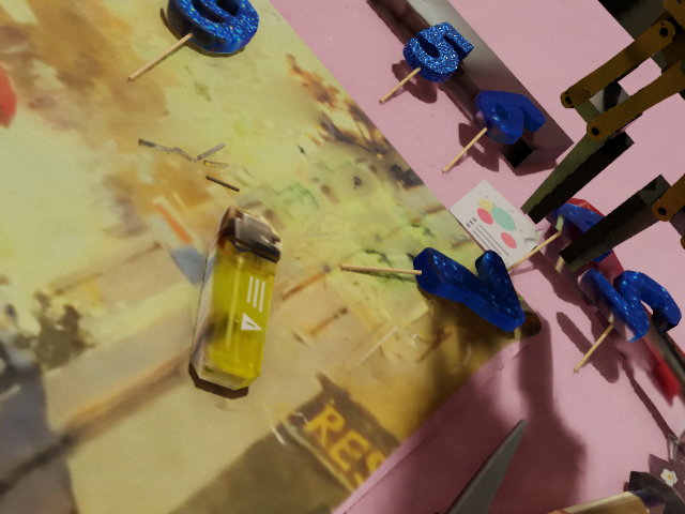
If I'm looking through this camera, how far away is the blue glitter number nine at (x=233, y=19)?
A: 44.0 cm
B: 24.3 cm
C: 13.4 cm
A

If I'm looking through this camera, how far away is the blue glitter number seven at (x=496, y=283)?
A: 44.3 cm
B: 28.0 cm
A

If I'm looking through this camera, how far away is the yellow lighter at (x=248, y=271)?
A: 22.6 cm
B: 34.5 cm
B

